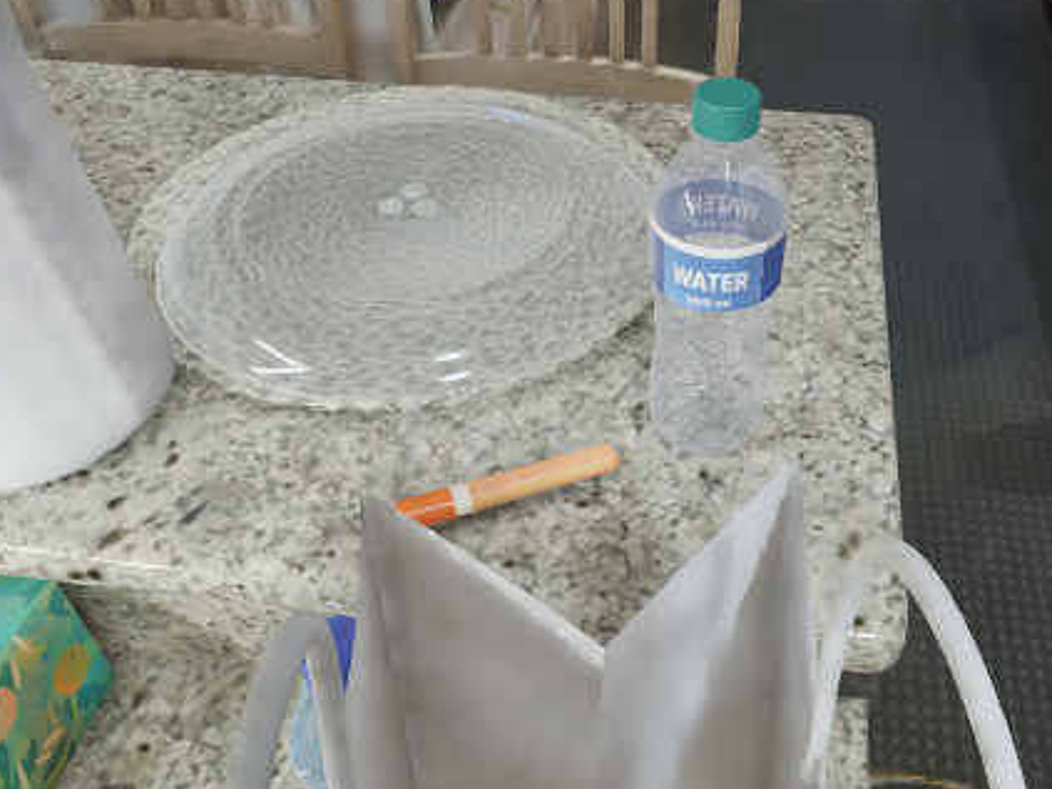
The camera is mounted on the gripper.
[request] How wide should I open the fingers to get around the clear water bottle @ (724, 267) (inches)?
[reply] 2.3
